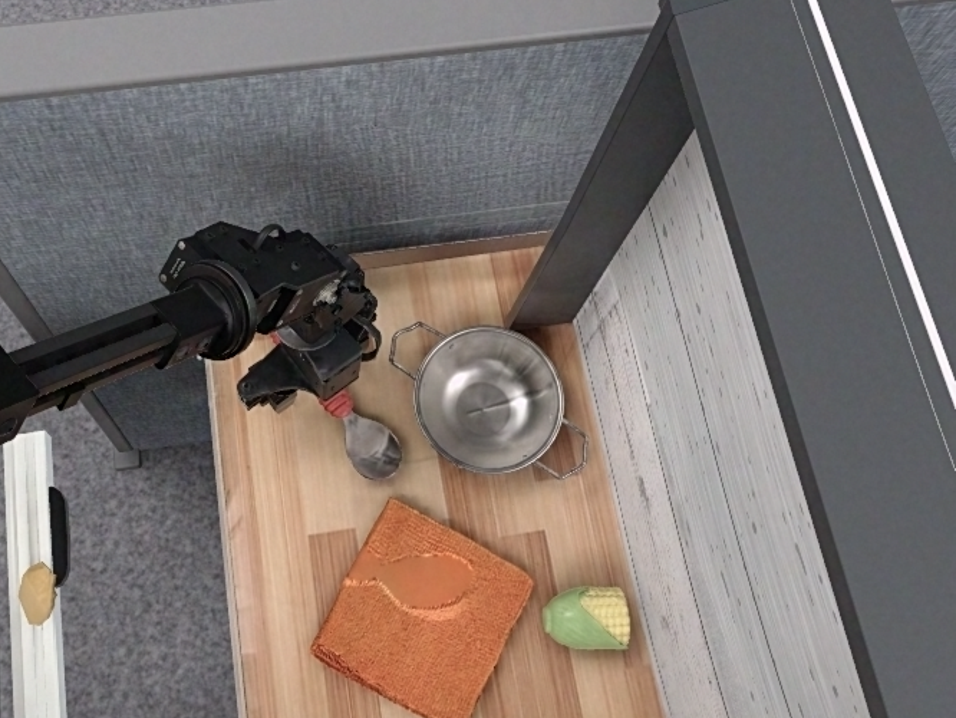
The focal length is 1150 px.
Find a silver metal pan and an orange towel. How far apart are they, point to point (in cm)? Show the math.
Silver metal pan: pixel (483, 414), depth ≈ 77.4 cm
Orange towel: pixel (460, 605), depth ≈ 71.6 cm
Gap in the image plane ≈ 11.0 cm
Depth gap = 77.4 - 71.6 = 5.8 cm
Distance = √(gap in the image plane² + depth gap²) = √(11.0² + 5.8²) = 12.4 cm
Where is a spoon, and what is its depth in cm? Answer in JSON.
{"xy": [362, 437], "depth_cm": 76.1}
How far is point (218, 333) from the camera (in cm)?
53.0
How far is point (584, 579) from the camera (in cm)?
73.5
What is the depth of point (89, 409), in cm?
114.2
